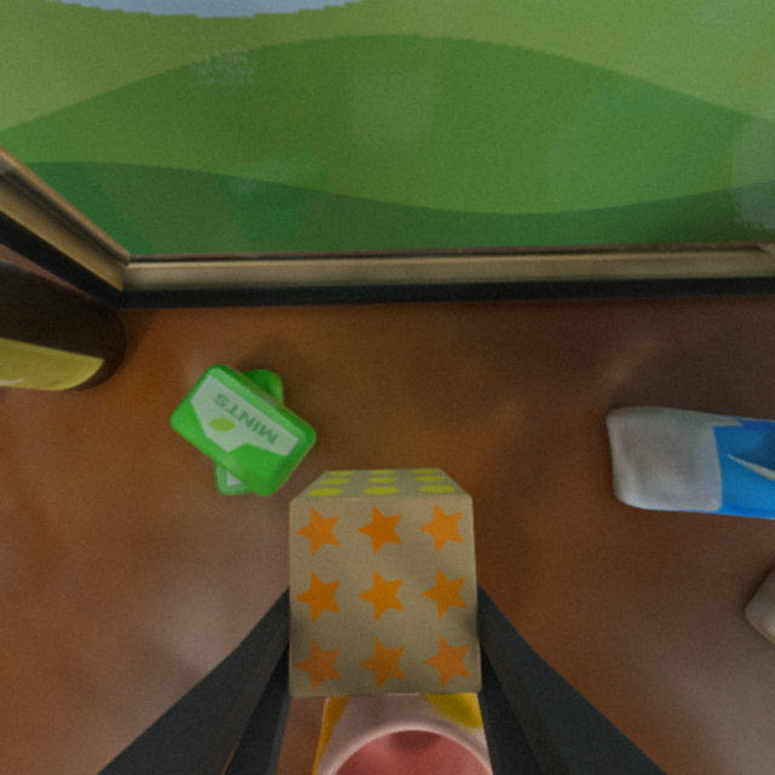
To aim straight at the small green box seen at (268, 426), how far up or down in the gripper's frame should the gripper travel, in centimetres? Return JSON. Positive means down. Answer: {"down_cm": -1.6}
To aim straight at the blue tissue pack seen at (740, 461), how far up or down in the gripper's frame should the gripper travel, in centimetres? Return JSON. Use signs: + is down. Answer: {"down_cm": -1.5}
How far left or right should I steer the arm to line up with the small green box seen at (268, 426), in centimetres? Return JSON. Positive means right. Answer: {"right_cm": -7.5}
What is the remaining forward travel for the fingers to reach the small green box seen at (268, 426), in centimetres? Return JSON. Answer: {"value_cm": 10.2}
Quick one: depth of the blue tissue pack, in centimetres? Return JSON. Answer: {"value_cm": 16.4}
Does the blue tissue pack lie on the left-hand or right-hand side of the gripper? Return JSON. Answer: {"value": "right"}
